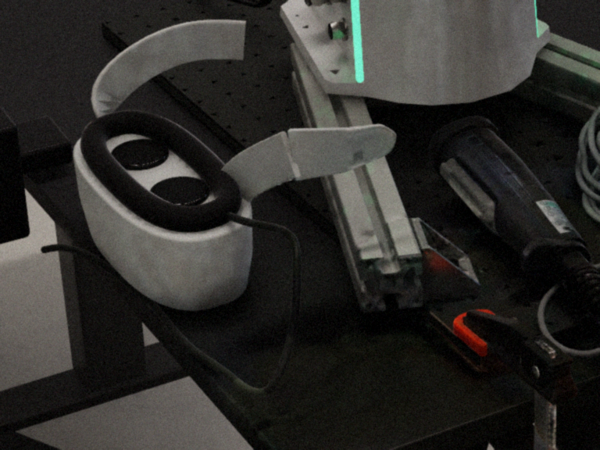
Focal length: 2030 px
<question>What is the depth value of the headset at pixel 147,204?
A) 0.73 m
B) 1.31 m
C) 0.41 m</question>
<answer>B)</answer>
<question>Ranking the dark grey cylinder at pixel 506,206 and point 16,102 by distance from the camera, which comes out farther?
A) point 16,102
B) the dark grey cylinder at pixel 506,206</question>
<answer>A)</answer>
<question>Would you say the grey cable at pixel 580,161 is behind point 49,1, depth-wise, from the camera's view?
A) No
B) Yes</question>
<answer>A)</answer>
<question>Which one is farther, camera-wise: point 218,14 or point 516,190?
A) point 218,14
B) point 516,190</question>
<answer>A)</answer>
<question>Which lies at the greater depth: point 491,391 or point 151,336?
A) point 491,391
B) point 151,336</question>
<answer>B)</answer>
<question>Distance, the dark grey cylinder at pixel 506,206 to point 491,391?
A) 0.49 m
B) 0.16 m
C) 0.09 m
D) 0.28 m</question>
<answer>B)</answer>
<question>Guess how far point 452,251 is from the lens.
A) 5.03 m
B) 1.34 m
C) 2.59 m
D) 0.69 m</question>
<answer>B)</answer>
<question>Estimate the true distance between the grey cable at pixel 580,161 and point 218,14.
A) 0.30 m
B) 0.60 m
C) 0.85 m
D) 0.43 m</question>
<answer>D)</answer>
